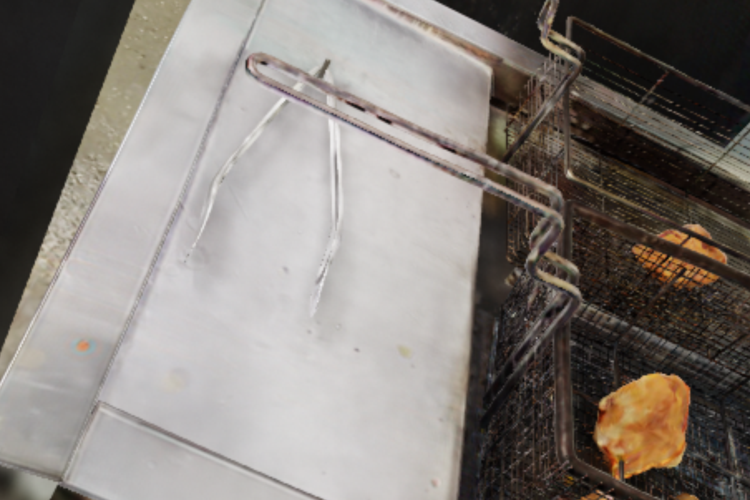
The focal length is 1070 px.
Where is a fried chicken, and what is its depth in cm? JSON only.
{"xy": [649, 407], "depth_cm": 77.9}
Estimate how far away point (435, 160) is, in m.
0.628
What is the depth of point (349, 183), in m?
0.845
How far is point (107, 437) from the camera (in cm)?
60.3
